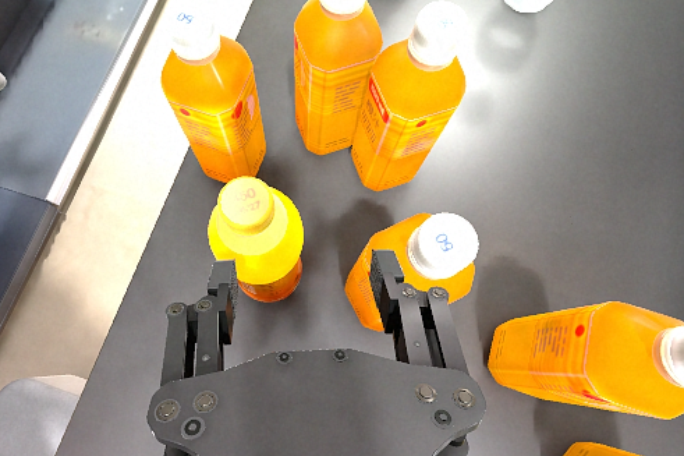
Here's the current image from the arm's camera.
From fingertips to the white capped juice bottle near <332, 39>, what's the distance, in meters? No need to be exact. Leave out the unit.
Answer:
0.20
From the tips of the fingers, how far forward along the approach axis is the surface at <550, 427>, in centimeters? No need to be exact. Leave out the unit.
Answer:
7
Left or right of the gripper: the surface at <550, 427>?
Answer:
right
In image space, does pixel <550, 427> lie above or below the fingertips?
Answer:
below
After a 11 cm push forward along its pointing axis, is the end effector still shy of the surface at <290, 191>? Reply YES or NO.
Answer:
YES
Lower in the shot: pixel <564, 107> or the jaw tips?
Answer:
the jaw tips
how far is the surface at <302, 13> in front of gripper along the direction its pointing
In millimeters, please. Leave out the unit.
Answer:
220
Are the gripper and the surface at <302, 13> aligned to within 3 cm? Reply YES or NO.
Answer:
NO
